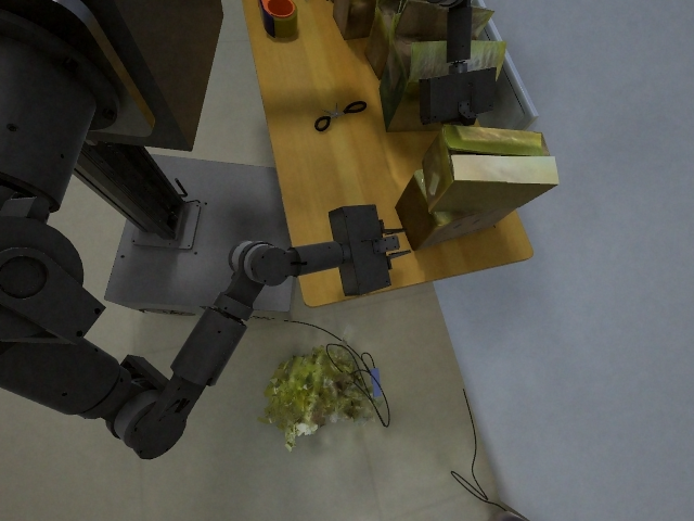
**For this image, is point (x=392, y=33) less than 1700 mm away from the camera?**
Yes.

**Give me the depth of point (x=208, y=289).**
1038 mm.

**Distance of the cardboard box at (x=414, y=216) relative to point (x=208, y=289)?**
712 mm.

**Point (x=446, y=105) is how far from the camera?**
655 mm.

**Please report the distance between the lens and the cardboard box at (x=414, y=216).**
711 mm.

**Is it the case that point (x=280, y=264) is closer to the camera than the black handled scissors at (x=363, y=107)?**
Yes.

